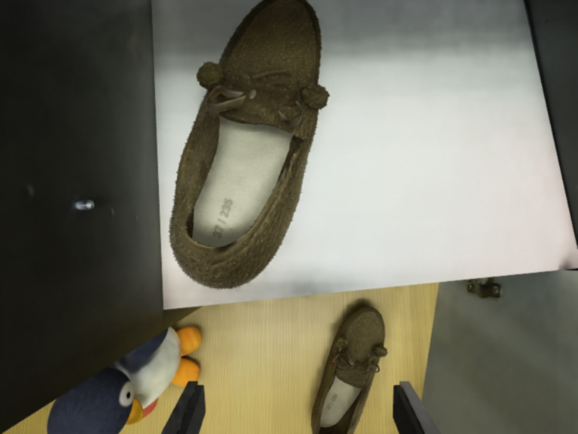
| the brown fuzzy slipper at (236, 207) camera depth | 24.3 cm |
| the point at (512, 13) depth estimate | 30.6 cm |
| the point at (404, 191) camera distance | 27.9 cm |
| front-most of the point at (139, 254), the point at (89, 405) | the point at (139, 254) |
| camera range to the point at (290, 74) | 22.1 cm |
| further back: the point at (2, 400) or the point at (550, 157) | the point at (550, 157) |
